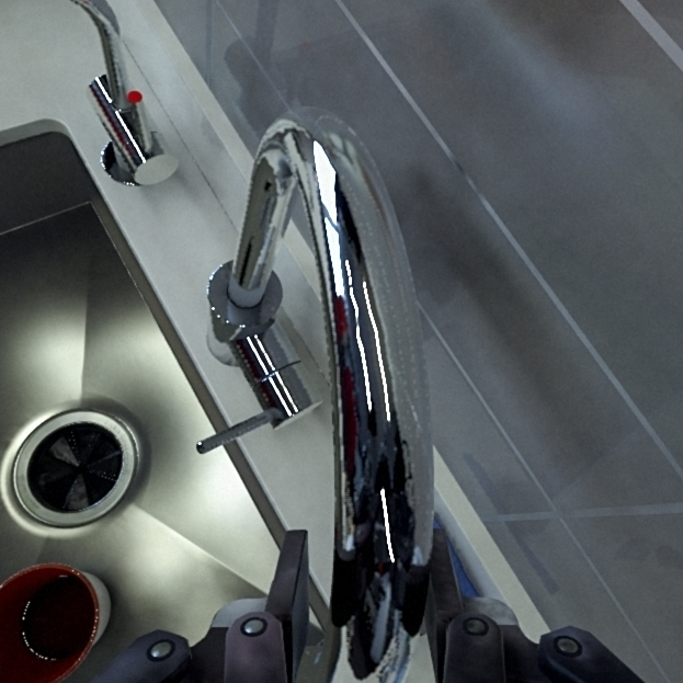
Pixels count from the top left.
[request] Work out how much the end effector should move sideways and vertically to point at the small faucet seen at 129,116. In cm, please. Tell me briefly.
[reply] You'd go 19.6 cm left and 17.9 cm up.
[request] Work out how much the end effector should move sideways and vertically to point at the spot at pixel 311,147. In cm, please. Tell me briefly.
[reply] You'd go 1.6 cm left and 12.2 cm up.
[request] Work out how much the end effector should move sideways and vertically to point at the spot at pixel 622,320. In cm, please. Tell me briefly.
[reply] You'd go 9.6 cm right and 6.2 cm up.
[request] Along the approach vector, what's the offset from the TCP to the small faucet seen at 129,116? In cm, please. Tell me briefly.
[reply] About 33.2 cm along the axis.
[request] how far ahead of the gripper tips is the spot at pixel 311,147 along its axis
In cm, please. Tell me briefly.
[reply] 1.7 cm from the fingertips.
